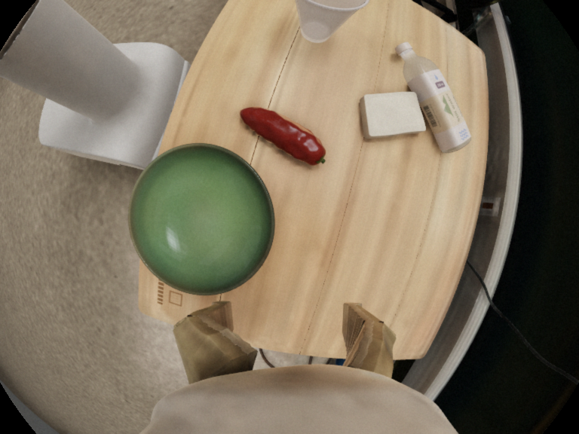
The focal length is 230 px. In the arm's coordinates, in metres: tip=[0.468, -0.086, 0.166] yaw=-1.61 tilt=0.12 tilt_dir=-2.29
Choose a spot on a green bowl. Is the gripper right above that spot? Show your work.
Green bowl: pixel (207, 211)
Spot straight below the gripper: (277, 255)
Offset right in the image ≈ -0.101 m
Offset up in the image ≈ 0.069 m
Image right, in the arm's axes = (cos(yaw), sin(yaw)) = (cos(-1.61), sin(-1.61)) = (-0.039, -0.999)
Image up, in the arm's axes = (-sin(yaw), cos(yaw)) = (0.999, -0.039)
Move = offset right × image right + offset up × image up = -0.101 × (-0.039, -0.999) + 0.069 × (0.999, -0.039) = (0.073, 0.098) m
New position = tip + move = (0.468, -0.086) + (0.073, 0.098) = (0.541, 0.012) m
Length of the move = √(0.073² + 0.098²) = 0.122 m
Lined up (within 0.02 m)? 0.122 ≥ 0.02, so no
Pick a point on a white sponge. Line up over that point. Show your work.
White sponge: pixel (403, 119)
Spot straight below the gripper: (277, 255)
Offset right in the image ≈ 0.203 m
Offset up in the image ≈ 0.219 m
Image right, in the arm's axes = (cos(yaw), sin(yaw)) = (cos(-1.61), sin(-1.61)) = (-0.039, -0.999)
Image up, in the arm's axes = (-sin(yaw), cos(yaw)) = (0.999, -0.039)
Move = offset right × image right + offset up × image up = 0.203 × (-0.039, -0.999) + 0.219 × (0.999, -0.039) = (0.211, -0.211) m
New position = tip + move = (0.468, -0.086) + (0.211, -0.211) = (0.679, -0.297) m
Length of the move = √(0.211² + (-0.211)²) = 0.298 m
Lined up to begin with (within 0.02 m)? 0.298 ≥ 0.02, so no
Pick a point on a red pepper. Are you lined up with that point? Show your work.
Red pepper: pixel (283, 133)
Spot straight below the gripper: (277, 255)
Offset right in the image ≈ 0.007 m
Offset up in the image ≈ 0.174 m
Image right, in the arm's axes = (cos(yaw), sin(yaw)) = (cos(-1.61), sin(-1.61)) = (-0.039, -0.999)
Image up, in the arm's axes = (-sin(yaw), cos(yaw)) = (0.999, -0.039)
Move = offset right × image right + offset up × image up = 0.007 × (-0.039, -0.999) + 0.174 × (0.999, -0.039) = (0.174, -0.014) m
New position = tip + move = (0.468, -0.086) + (0.174, -0.014) = (0.642, -0.100) m
Length of the move = √(0.174² + (-0.014)²) = 0.175 m
Lined up (within 0.02 m)? 0.175 ≥ 0.02, so no
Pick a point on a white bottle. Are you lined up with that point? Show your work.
White bottle: pixel (449, 130)
Spot straight below the gripper: (277, 255)
Offset right in the image ≈ 0.284 m
Offset up in the image ≈ 0.207 m
Image right, in the arm's axes = (cos(yaw), sin(yaw)) = (cos(-1.61), sin(-1.61)) = (-0.039, -0.999)
Image up, in the arm's axes = (-sin(yaw), cos(yaw)) = (0.999, -0.039)
Move = offset right × image right + offset up × image up = 0.284 × (-0.039, -0.999) + 0.207 × (0.999, -0.039) = (0.196, -0.292) m
New position = tip + move = (0.468, -0.086) + (0.196, -0.292) = (0.664, -0.378) m
Length of the move = √(0.196² + (-0.292)²) = 0.352 m
Lined up (within 0.02 m)? 0.352 ≥ 0.02, so no
